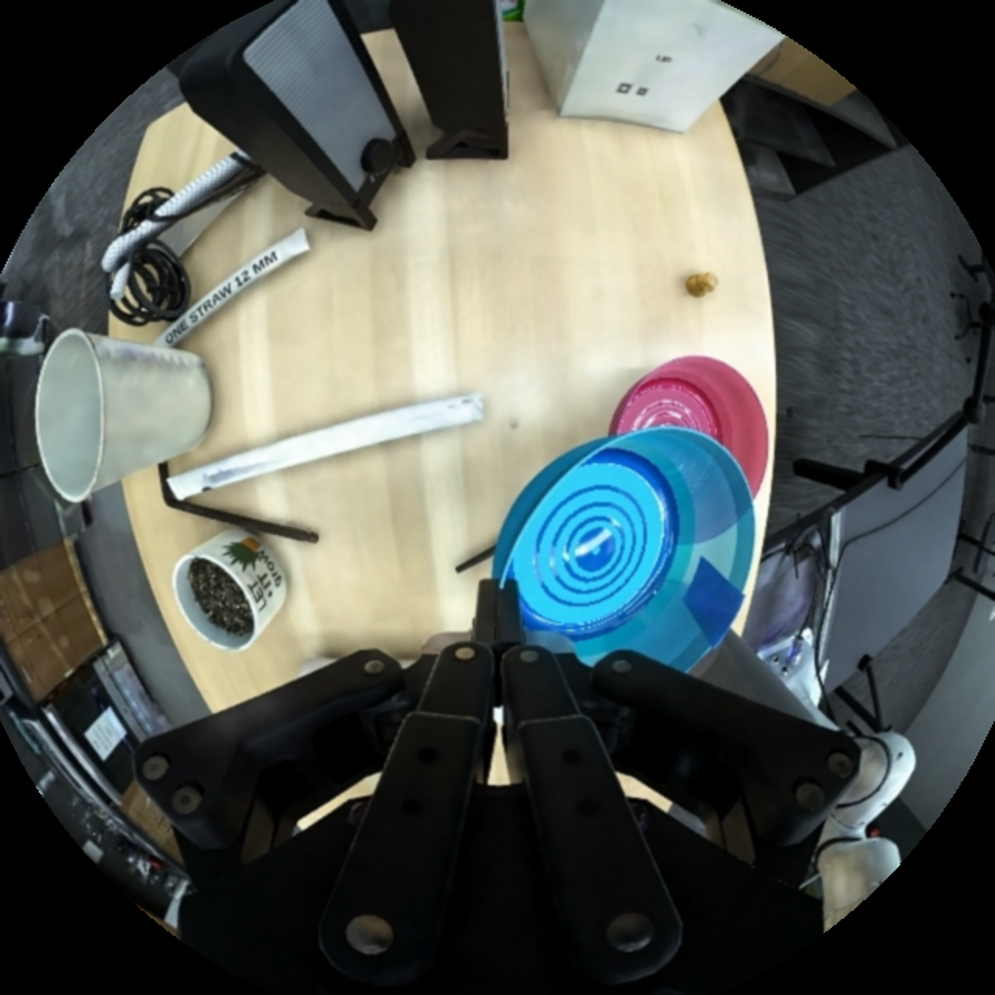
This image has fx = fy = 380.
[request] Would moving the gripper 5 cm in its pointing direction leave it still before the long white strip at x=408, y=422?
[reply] Yep
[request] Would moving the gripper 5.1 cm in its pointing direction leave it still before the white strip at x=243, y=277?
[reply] Yep
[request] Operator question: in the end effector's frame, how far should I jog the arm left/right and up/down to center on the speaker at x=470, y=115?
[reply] 1.6 cm left, 24.9 cm up
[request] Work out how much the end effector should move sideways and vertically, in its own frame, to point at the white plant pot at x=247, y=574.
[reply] 16.8 cm left, 3.7 cm down
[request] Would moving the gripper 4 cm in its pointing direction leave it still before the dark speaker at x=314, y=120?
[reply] Nope
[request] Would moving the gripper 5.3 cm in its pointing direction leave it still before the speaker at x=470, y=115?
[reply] Yep
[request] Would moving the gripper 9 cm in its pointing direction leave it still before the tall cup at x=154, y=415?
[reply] Nope
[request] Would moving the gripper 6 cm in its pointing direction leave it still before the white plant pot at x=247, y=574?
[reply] Yep
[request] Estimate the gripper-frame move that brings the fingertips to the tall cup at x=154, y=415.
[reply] 20.3 cm left, 7.4 cm up, 5.2 cm forward
